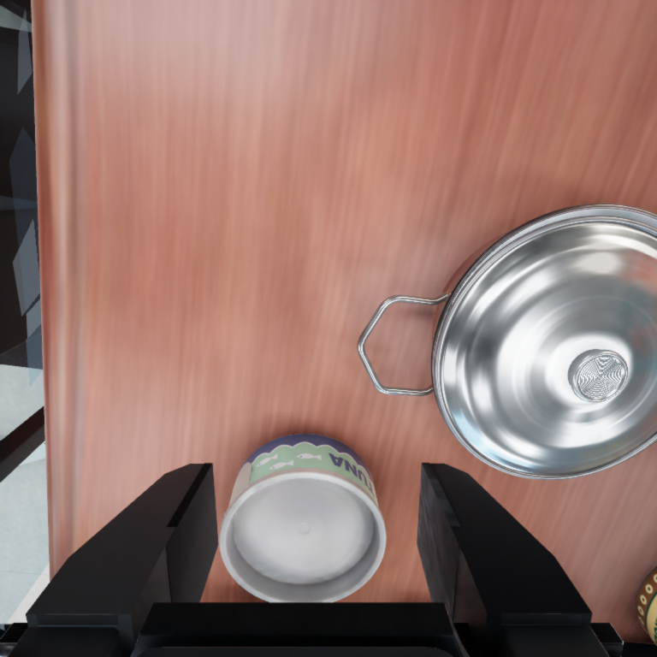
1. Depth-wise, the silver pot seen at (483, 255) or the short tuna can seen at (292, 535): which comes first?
silver pot
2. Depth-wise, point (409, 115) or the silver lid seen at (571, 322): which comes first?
silver lid seen at (571, 322)
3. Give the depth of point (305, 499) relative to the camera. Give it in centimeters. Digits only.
17.8
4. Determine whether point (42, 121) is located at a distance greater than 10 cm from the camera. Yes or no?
yes
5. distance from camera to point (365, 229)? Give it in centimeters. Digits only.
16.9
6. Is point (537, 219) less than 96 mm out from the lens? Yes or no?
no
